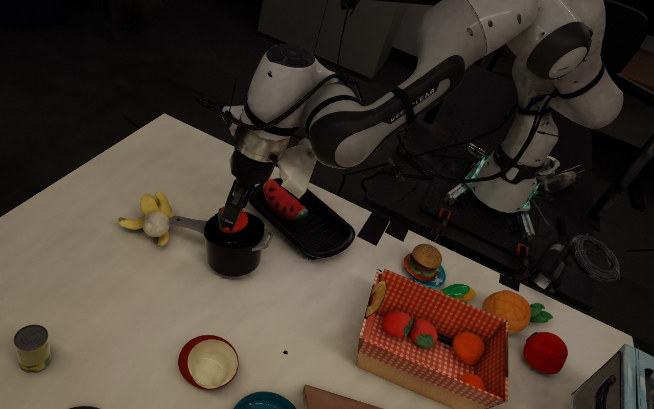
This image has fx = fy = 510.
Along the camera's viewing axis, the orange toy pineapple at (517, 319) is 103.1 cm out.
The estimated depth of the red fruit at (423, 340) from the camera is 96.0 cm.
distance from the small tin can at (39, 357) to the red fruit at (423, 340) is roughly 64.0 cm
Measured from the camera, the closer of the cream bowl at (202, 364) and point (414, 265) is the cream bowl at (202, 364).
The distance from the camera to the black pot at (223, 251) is 93.8 cm.
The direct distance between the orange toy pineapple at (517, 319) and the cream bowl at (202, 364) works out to 62.0 cm.
